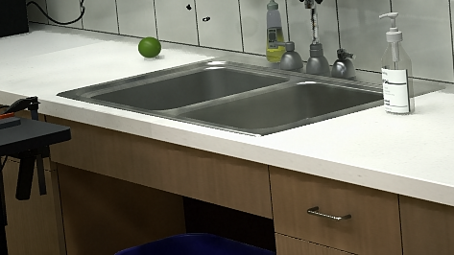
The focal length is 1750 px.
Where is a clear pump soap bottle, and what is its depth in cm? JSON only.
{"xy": [397, 96], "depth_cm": 377.2}
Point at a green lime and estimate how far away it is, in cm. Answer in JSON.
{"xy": [153, 51], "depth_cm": 470.1}
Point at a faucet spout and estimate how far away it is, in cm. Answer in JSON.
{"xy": [315, 40], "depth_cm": 429.1}
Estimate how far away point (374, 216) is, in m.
3.412
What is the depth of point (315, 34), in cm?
428.8
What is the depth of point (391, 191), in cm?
330.8
